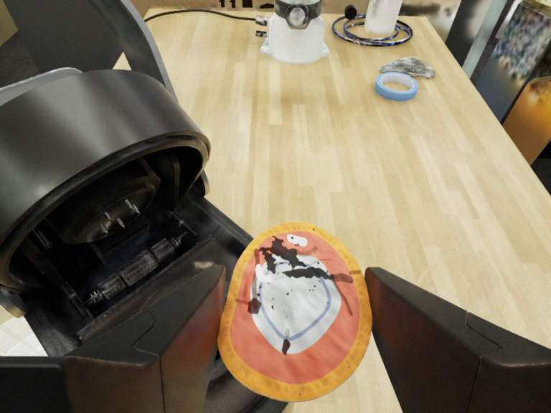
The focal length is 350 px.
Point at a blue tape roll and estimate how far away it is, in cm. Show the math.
Location: (387, 75)
Edge pixels: (375, 82), (417, 90)
Size in pixels = √((417 - 375)² + (90 - 82)²) = 43 px
Physical size ≈ 9.8 cm
Depth = focal length × physical size / size in pixels = 350 × 9.8 / 43 = 79.8 cm
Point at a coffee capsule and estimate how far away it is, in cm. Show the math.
Location: (283, 322)
Edge pixels: (277, 400), (321, 228)
Size in pixels = √((321 - 277)² + (400 - 228)²) = 178 px
Physical size ≈ 5.4 cm
Depth = focal length × physical size / size in pixels = 350 × 5.4 / 178 = 10.6 cm
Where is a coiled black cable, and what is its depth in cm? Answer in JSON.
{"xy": [376, 41], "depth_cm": 99.8}
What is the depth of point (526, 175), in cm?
66.6
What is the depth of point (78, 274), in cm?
22.5
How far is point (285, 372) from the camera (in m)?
0.091
